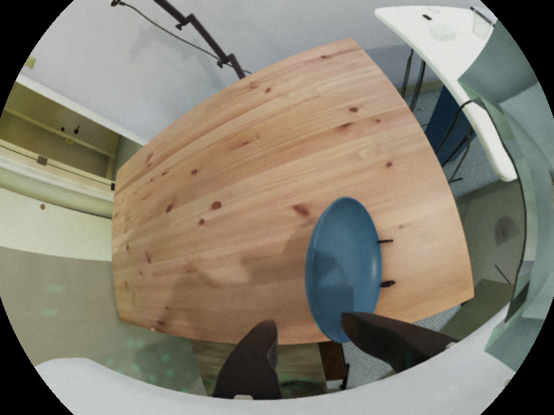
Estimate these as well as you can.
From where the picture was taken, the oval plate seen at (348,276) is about 265 mm away.
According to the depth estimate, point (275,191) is 419 mm from the camera.
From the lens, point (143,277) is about 549 mm away.
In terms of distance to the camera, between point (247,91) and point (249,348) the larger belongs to point (247,91).
